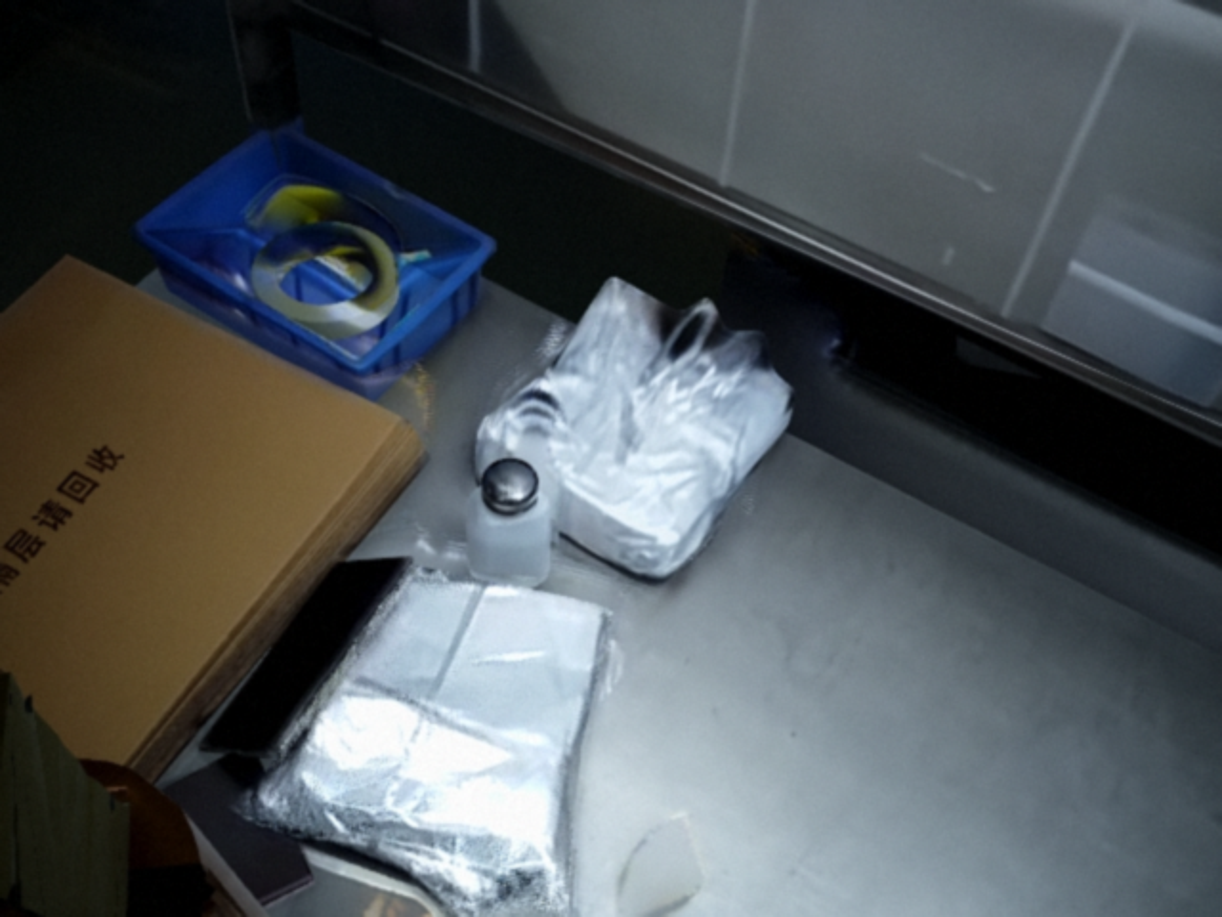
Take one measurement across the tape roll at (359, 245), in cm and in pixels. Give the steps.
Real span ~ 12.3 cm
Opposite edges: (271, 240), (391, 311)
Span in pixels = sqrt((391 - 271)**2 + (311 - 240)**2) = 139 px
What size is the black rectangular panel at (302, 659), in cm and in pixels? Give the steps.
Real span ~ 17.2 cm
Opposite edges: (232, 754), (379, 557)
Span in pixels = sqrt((379 - 232)**2 + (754 - 557)**2) = 246 px
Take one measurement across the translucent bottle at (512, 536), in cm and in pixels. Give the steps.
Real span ~ 5.9 cm
Opposite edges: (466, 534), (549, 539)
Span in pixels = sqrt((549 - 466)**2 + (539 - 534)**2) = 83 px
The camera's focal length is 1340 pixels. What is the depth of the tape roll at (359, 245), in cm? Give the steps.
Distance from the camera = focal length * real span / span in pixels = 1340 * 12.3 / 139 = 118.6 cm
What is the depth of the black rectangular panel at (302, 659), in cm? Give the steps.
Distance from the camera = focal length * real span / span in pixels = 1340 * 17.2 / 246 = 93.7 cm
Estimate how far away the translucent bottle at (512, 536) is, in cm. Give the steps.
Distance from the camera = focal length * real span / span in pixels = 1340 * 5.9 / 83 = 95.3 cm
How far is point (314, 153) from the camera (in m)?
1.170
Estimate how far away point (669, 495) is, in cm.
100.4
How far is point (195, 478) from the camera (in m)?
0.977
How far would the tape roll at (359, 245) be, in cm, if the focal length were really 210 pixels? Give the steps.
Distance from the camera = focal length * real span / span in pixels = 210 * 12.3 / 139 = 18.6 cm
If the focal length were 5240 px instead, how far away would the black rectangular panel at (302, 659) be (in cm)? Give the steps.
Distance from the camera = focal length * real span / span in pixels = 5240 * 17.2 / 246 = 366.4 cm
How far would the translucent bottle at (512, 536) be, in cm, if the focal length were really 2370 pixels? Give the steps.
Distance from the camera = focal length * real span / span in pixels = 2370 * 5.9 / 83 = 168.5 cm
